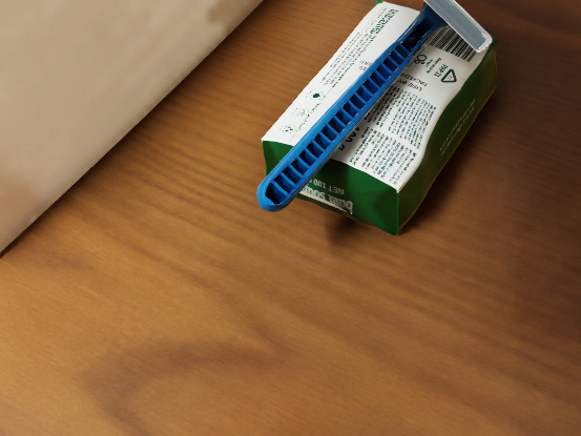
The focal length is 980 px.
Q: Pixel column 9, row 313 or pixel column 240, row 12, farther from camera? Answer in JSON.
A: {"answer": "pixel column 240, row 12"}
Q: So how far is pixel column 305, row 327 from the blue razor at pixel column 379, row 69 in cm? Answer in JSON.
A: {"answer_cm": 9.6}
Q: How much distance separates the camera from pixel column 163, row 2 in cm? Answer in JSON.
A: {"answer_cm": 38.5}
Q: Out of pixel column 262, row 14 and pixel column 305, row 327, which is closer in? Answer in JSON.
A: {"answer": "pixel column 305, row 327"}
